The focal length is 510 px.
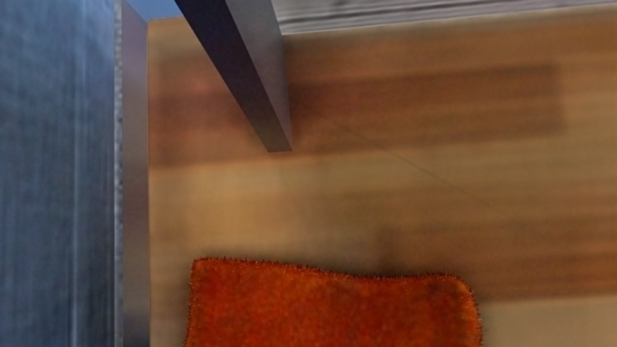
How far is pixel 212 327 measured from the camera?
185 millimetres

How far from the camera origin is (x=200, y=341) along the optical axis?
184mm

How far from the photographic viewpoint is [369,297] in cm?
17.5

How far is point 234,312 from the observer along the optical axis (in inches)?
7.28

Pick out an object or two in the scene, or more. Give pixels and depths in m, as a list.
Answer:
- folded orange towel (231,320): 0.185 m

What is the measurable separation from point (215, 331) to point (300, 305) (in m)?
0.032

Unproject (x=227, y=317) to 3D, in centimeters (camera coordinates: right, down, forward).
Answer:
(-2.9, 5.2, 18.5)

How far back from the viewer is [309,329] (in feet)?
0.596

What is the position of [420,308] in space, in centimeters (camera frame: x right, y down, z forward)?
(3.7, 4.4, 16.7)

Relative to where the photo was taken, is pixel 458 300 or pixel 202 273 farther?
pixel 202 273

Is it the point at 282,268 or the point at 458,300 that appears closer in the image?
the point at 458,300

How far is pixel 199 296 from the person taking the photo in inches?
7.30

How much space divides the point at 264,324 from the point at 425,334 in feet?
0.185

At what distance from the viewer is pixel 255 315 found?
184 mm

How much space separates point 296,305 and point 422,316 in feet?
0.147

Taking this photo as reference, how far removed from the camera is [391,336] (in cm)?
16.9

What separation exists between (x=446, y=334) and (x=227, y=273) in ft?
0.259
